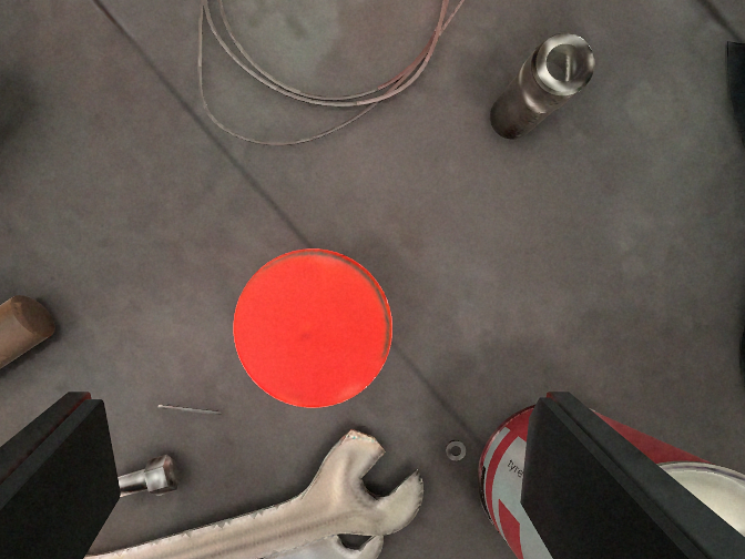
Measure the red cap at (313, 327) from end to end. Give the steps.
Actual span ≈ 5.5 cm
Edge pixels: (313, 248), (313, 408)
Apparent span = 408 - 248 = 160 px
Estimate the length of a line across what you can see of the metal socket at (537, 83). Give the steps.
Actual span ≈ 2.1 cm
Edge pixels: (521, 67), (560, 106)
Apparent span = √((560 - 521)² + (106 - 67)²) = 55 px
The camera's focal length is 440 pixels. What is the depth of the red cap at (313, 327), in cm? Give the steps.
Depth = focal length × actual span / apparent span = 440 × 5.5 / 160 = 15.1 cm
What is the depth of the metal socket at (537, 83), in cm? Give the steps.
Depth = focal length × actual span / apparent span = 440 × 2.1 / 55 = 16.8 cm
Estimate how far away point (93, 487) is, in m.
0.078
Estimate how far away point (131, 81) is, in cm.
19.9
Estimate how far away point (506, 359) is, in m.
0.200
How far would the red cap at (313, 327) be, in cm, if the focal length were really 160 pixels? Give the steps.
Depth = focal length × actual span / apparent span = 160 × 5.5 / 160 = 5.5 cm
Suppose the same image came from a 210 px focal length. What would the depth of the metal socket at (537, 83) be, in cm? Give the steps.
Depth = focal length × actual span / apparent span = 210 × 2.1 / 55 = 8.0 cm
